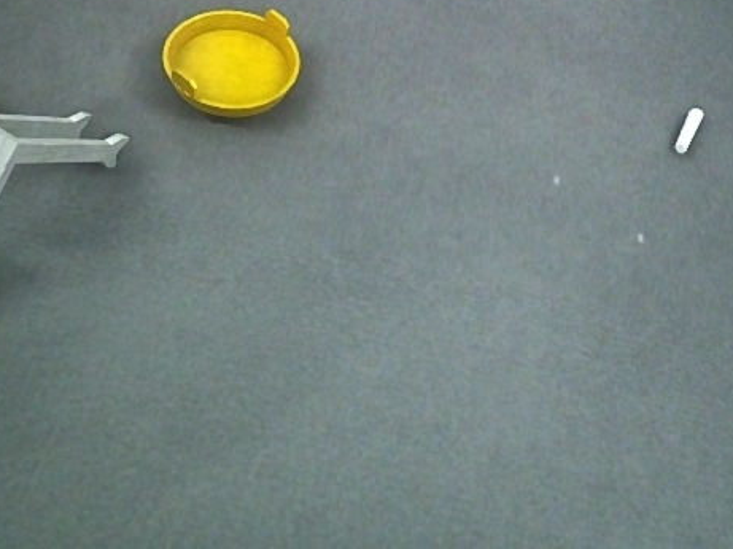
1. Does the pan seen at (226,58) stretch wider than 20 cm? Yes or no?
no
